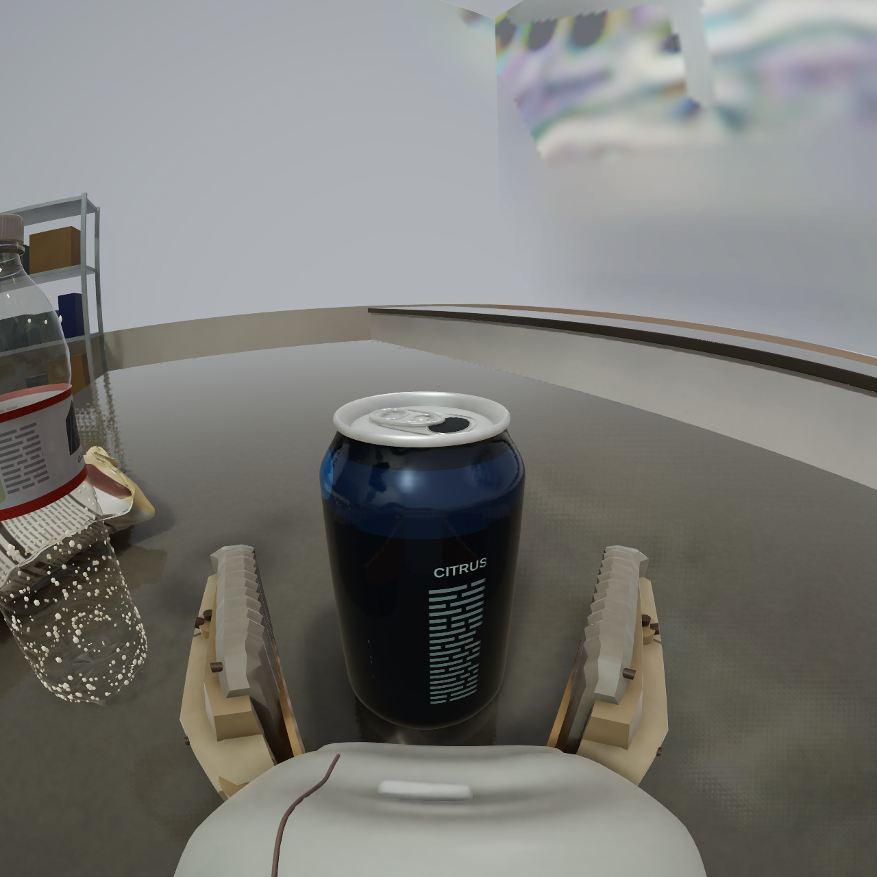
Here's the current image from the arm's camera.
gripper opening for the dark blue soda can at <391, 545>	59 mm
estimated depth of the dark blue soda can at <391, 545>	115 mm
